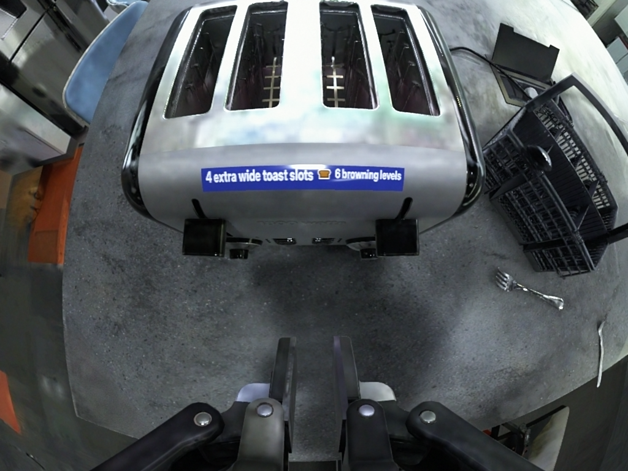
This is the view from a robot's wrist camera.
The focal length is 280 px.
> Camera-wise, the black silver toaster near 249,165 or the silver fork near 555,301, which is closer?
The black silver toaster
> Camera-wise, point 402,366 or point 257,196, which is closer?
Point 257,196
> Camera-wise, point 222,147 or point 261,226, which is closer?
Point 222,147
> Camera-wise, point 189,287 or point 288,240, which is closer?
Point 288,240
> What's the distance from my viewpoint to point 214,250?
Roughly 18 cm
> In the actual world, the black silver toaster near 249,165 is how far from the silver fork near 555,301?
Roughly 49 cm
> How far do you reckon point 288,240 is from point 261,226?
Roughly 7 cm
